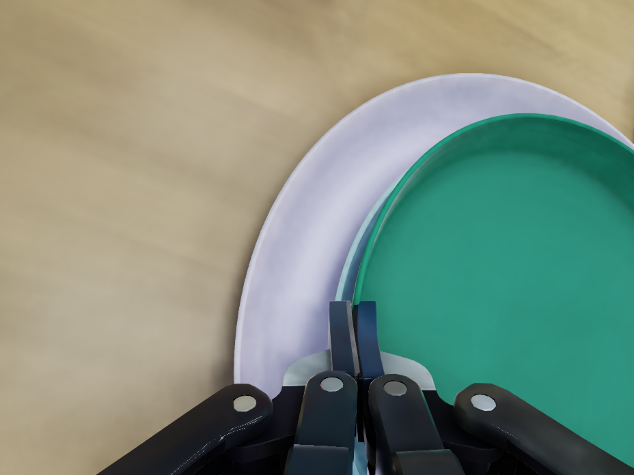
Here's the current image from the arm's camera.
does the point at [385, 238] sit further than 40 cm away from the lens
Yes or no?
Answer: no
does the point at [522, 323] sit further than 40 cm away from the lens
Yes or no?
Answer: no
does the point at [402, 361] sit further than 30 cm away from the lens
Yes or no?
Answer: no
does the point at [494, 304] sit further than 44 cm away from the lens
Yes or no?
Answer: no
does the point at [370, 199] sit further than 8.9 cm away from the lens
Yes or no?
Answer: yes
does the point at [507, 377] sit further than 9 cm away from the lens
Yes or no?
Answer: yes
Depth of the point at [569, 382] from the viewer? Tell me briefly.
Answer: I'd estimate 19.0 cm.
Report the point-to-point distance between the point at [569, 382] and the point at [370, 199]. Tell me briefly.
Answer: roughly 10.8 cm
